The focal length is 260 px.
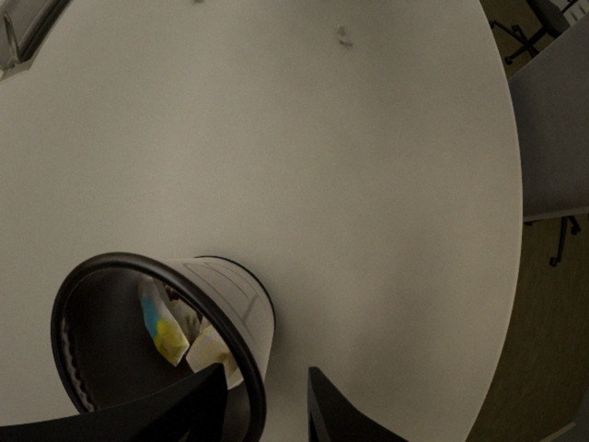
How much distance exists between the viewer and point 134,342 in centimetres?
12.0

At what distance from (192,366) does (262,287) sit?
0.216 ft

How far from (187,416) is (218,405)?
23 millimetres

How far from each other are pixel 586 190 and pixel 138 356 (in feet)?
1.166

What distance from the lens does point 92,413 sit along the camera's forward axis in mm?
26

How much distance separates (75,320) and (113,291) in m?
0.026

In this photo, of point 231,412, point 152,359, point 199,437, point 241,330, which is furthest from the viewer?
point 152,359

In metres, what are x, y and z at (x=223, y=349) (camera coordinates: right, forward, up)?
(-0.035, 0.112, -0.062)

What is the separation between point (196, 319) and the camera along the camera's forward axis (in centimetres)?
12.9

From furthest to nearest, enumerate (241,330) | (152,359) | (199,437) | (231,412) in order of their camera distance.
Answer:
(152,359) → (231,412) → (241,330) → (199,437)

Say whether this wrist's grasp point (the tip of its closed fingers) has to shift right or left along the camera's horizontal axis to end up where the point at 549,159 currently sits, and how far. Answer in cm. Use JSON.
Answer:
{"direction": "right", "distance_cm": 25.7}

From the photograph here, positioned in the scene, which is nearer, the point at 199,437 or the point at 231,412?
the point at 199,437

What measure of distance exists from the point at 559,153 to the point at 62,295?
354 mm

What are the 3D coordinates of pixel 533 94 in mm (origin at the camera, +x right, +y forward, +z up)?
(250, 165, 132)

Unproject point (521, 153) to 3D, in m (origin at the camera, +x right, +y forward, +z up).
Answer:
(0.248, 0.200, 0.074)

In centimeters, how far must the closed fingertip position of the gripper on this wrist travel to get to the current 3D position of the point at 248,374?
1.5

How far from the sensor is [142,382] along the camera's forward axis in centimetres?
10.6

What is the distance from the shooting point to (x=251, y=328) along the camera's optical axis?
9.0cm

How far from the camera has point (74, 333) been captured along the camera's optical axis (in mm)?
76

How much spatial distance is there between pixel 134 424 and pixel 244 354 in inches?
1.51

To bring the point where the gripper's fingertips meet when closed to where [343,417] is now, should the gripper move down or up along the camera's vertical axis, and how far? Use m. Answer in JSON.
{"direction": "up", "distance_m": 0.016}

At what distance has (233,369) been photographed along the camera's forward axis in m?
0.120

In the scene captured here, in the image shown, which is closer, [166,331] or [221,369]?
[221,369]

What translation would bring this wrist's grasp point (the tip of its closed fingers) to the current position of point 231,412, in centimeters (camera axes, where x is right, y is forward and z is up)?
(-2.1, 2.5, -4.0)

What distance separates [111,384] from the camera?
0.087 metres

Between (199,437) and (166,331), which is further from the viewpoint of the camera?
(166,331)

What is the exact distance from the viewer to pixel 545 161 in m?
0.166
